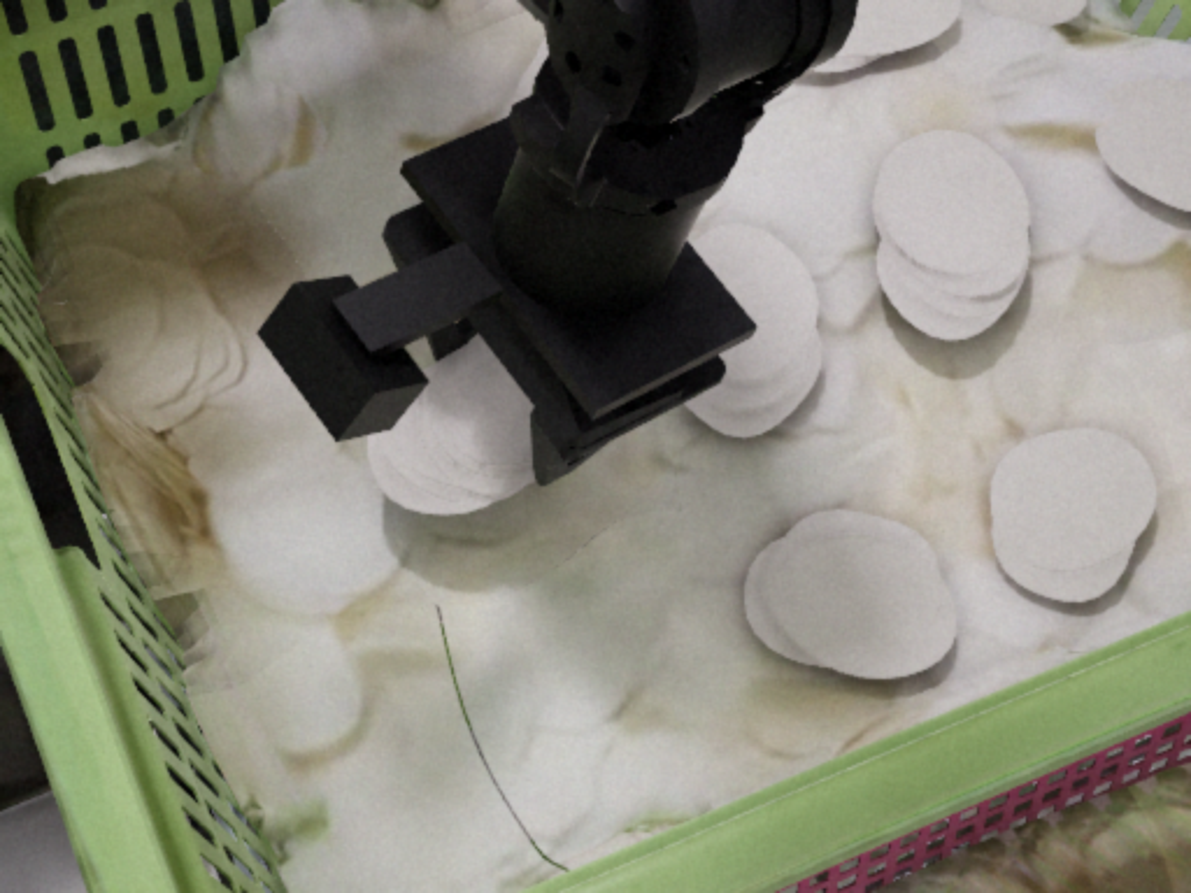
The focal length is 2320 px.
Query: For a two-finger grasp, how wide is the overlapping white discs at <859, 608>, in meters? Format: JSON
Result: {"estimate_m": 0.075}
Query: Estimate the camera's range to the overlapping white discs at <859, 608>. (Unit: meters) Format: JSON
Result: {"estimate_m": 0.818}
